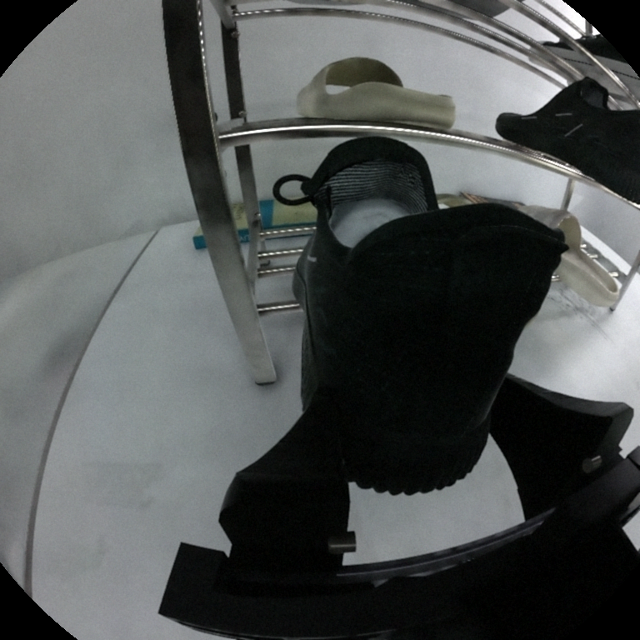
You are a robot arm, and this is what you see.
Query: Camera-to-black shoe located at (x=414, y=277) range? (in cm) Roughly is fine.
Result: 8 cm.
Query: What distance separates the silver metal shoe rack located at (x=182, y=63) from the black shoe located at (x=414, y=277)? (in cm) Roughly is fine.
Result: 15 cm.
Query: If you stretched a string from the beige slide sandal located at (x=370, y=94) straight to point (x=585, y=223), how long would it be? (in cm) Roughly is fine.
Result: 121 cm.
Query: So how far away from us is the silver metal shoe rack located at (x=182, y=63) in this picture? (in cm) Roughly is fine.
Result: 8 cm.
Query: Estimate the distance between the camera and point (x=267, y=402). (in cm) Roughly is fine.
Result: 25 cm.
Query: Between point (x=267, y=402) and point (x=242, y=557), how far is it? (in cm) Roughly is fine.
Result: 21 cm.
